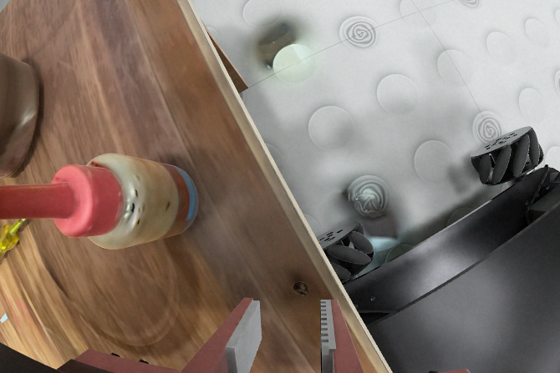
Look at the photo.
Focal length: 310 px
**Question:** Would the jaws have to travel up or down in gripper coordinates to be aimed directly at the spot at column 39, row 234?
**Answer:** Up.

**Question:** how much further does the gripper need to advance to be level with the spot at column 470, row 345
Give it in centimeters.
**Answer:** 19.3 centimeters.

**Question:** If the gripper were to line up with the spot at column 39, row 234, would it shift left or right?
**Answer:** Left.

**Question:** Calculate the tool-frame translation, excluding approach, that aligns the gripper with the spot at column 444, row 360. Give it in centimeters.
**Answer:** Right: 16.6 centimeters, then down: 15.5 centimeters.

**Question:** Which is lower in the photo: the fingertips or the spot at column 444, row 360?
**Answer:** The spot at column 444, row 360.

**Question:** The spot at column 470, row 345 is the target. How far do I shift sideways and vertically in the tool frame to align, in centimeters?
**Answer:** Right: 20.1 centimeters, then down: 13.8 centimeters.

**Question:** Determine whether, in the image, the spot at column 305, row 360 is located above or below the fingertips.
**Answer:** Below.

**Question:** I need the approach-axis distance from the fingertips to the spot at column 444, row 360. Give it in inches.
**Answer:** 7.6 inches.

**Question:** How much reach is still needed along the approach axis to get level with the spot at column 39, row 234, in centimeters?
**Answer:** 4.2 centimeters.

